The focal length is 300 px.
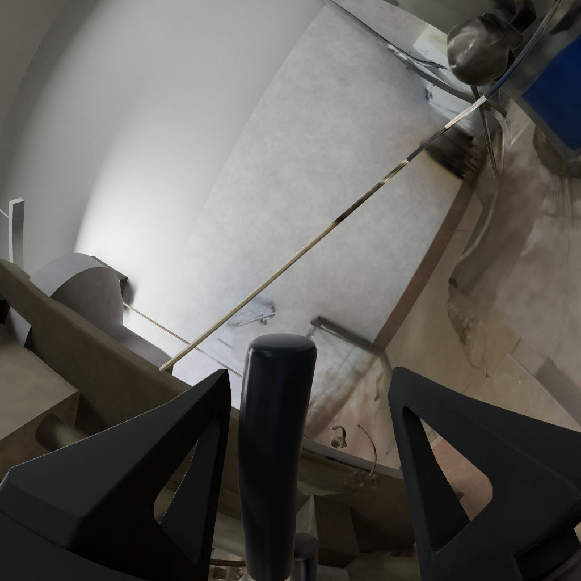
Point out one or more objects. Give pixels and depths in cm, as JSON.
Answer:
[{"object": "dark-handled lever", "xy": [274, 425], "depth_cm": 6.9}, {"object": "thin wire", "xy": [481, 99], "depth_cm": 26.4}]

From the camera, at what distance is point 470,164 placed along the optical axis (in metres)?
1.05

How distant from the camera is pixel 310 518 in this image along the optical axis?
11.24 inches

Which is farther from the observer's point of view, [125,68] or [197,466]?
[125,68]

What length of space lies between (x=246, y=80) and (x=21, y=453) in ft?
4.54

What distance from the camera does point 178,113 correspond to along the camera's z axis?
43.00 inches

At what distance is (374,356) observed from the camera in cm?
128.5

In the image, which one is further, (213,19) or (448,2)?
(213,19)

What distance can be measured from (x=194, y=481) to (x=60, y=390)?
33.9cm

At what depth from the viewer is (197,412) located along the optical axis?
0.06 m

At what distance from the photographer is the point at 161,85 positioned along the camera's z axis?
105.9 centimetres

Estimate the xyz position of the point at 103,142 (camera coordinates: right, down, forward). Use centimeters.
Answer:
(-93.0, -73.5, 113.7)

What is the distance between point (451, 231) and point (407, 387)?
126.8 centimetres

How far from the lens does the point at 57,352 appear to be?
0.982 feet

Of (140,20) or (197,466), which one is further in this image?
(140,20)

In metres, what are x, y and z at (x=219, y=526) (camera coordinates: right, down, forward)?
(-0.076, 0.253, 0.240)

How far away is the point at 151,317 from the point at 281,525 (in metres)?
1.43

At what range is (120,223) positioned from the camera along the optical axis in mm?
1229
